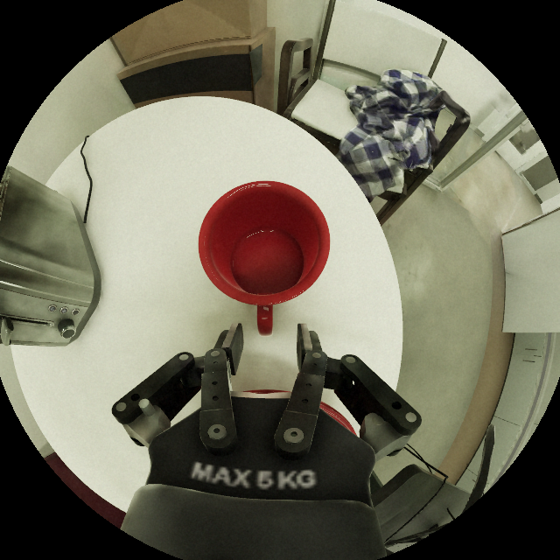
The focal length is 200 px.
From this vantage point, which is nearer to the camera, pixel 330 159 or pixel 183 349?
pixel 183 349

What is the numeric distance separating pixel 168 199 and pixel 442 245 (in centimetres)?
144.8

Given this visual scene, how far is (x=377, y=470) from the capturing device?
0.806 meters

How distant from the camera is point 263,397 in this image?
0.259 ft

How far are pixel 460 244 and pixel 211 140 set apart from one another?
62.74 inches

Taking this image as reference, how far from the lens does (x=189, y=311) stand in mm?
205

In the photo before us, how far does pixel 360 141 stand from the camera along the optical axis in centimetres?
43.1

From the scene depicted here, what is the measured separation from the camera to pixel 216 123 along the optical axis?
0.803 ft

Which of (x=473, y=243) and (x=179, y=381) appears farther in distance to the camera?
(x=473, y=243)

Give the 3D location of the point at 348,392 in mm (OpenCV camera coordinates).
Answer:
(39, 64, 100)

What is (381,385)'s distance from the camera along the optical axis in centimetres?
7.9

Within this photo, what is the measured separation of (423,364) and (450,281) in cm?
55.3

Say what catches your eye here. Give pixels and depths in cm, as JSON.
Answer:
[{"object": "blue checkered cloth", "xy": [381, 122], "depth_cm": 42.2}, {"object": "chair", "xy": [330, 117], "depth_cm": 45.1}, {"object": "red mug", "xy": [279, 224], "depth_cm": 20.1}]

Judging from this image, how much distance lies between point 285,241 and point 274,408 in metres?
0.171

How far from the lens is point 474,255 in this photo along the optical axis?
1.027m

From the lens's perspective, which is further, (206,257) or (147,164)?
(147,164)

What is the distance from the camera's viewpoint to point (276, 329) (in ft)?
0.673

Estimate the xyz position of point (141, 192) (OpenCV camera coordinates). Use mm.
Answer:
(-197, -125, 225)
